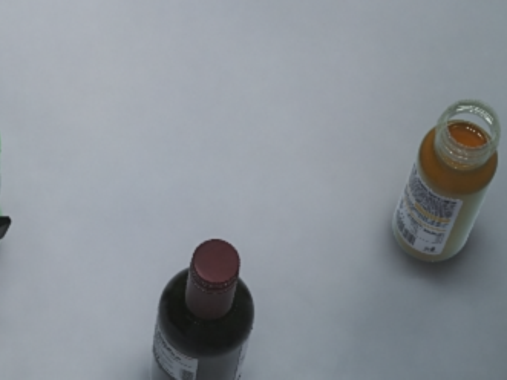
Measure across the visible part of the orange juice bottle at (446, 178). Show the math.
Real span ≈ 5.2 cm
Edge pixels: (412, 163), (485, 195)
Span in pixels = √((485 - 412)² + (195 - 163)²) = 80 px
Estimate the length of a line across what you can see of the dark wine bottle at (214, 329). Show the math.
Real span ≈ 5.9 cm
Edge pixels: (156, 321), (249, 334)
Span in pixels = √((249 - 156)² + (334 - 321)²) = 94 px
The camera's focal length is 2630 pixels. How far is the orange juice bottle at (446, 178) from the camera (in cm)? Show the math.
Distance from the camera = focal length × real span / span in pixels = 2630 × 5.2 / 80 = 170.9 cm
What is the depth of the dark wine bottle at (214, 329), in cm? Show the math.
Distance from the camera = focal length × real span / span in pixels = 2630 × 5.9 / 94 = 165.1 cm
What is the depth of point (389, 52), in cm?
189.3
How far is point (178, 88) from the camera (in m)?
1.876
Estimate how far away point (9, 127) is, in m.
1.859
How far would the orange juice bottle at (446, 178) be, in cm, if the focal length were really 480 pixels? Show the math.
Distance from the camera = focal length × real span / span in pixels = 480 × 5.2 / 80 = 31.2 cm
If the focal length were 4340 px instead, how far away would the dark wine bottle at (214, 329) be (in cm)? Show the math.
Distance from the camera = focal length × real span / span in pixels = 4340 × 5.9 / 94 = 272.4 cm
